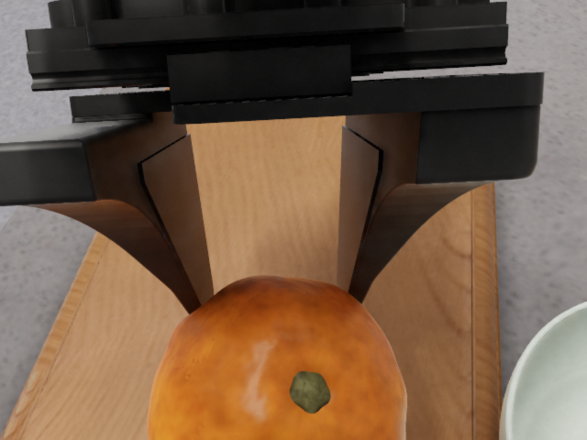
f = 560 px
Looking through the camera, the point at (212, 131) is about 35.0 cm away.
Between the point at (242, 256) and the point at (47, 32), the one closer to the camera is the point at (47, 32).
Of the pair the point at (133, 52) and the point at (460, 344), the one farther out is the point at (460, 344).
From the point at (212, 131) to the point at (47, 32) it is 26.0 cm.
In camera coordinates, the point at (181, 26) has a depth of 8.5 cm.
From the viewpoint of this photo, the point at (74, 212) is 11.7 cm away.
